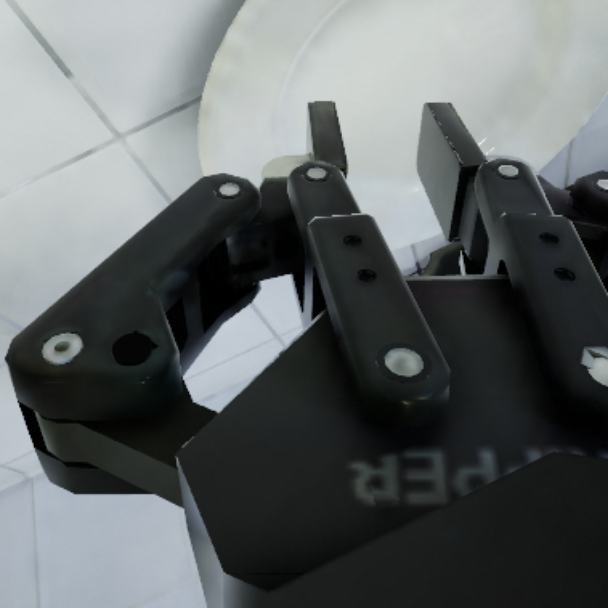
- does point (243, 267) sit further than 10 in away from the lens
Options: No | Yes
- No
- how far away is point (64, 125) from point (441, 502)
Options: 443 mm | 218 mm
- 218 mm
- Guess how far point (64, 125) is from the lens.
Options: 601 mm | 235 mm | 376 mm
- 235 mm
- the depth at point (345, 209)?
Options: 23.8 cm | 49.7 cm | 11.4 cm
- 11.4 cm
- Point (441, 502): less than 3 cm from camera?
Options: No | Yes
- No
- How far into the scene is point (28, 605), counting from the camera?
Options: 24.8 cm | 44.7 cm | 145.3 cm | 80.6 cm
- 44.7 cm
